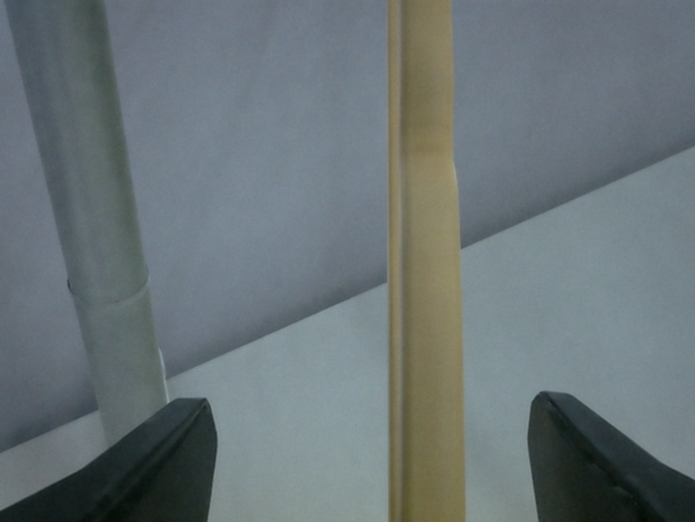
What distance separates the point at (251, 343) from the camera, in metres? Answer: Approximately 0.580 m.
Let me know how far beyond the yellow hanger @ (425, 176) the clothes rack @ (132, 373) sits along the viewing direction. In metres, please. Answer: 0.208 m, approximately.
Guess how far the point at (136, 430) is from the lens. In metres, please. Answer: 0.127 m from the camera.
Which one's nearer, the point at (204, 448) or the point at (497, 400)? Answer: The point at (204, 448) is closer.
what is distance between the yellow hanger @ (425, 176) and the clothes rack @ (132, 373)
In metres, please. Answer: roughly 0.224 m
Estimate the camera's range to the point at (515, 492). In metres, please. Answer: Looks like 0.506 m.
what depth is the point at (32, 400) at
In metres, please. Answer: The depth is 0.558 m.
